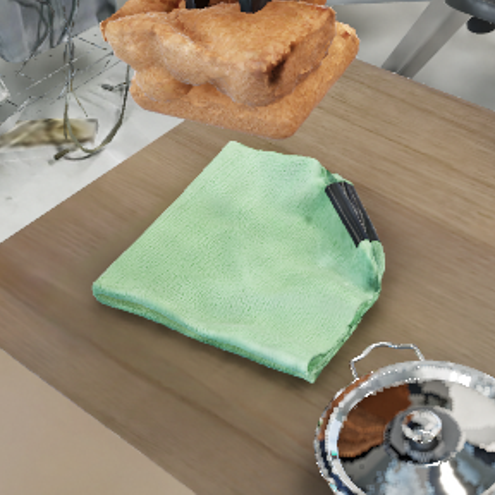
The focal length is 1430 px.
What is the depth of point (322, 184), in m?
0.833
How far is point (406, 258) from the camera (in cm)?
80.9
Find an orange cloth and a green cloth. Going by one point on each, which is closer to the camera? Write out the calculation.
Orange cloth: at (229, 47), depth ≈ 71.0 cm
Green cloth: at (267, 263), depth ≈ 81.4 cm
Comparison: 71.0 < 81.4
Closer to the camera: orange cloth
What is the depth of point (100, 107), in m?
2.333
